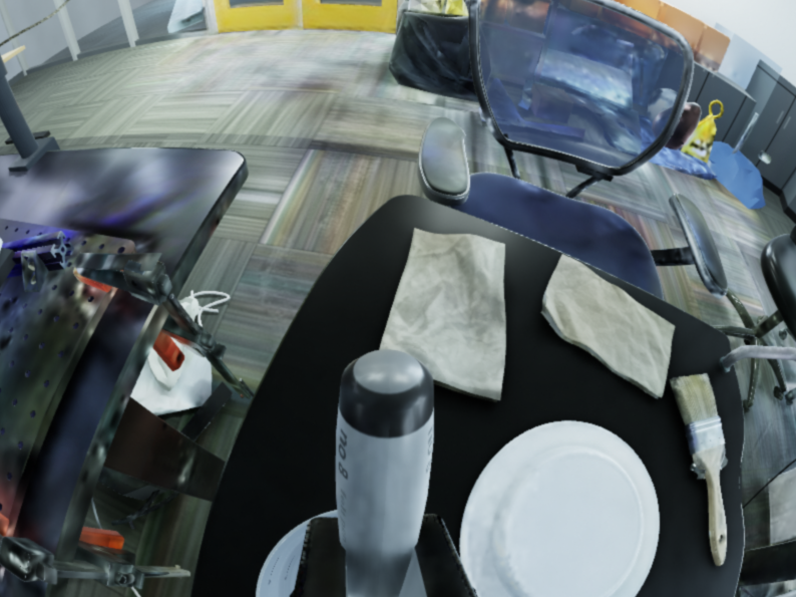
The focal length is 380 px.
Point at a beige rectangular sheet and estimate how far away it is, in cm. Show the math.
Location: (445, 287)
Edge pixels: (396, 292), (506, 325)
Size in pixels = √((506 - 396)² + (325 - 292)²) = 115 px
True size ≈ 10.7 cm
Depth = focal length · true size / size in pixels = 380 · 10.7 / 115 = 35.4 cm
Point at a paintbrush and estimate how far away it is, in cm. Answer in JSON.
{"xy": [701, 442], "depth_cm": 24.4}
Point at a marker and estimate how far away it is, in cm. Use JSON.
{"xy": [385, 516], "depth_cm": 3.6}
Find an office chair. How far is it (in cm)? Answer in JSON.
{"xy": [561, 79], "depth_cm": 74.1}
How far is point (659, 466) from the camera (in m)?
0.251
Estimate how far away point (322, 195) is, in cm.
148.4
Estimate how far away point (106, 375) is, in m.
0.225
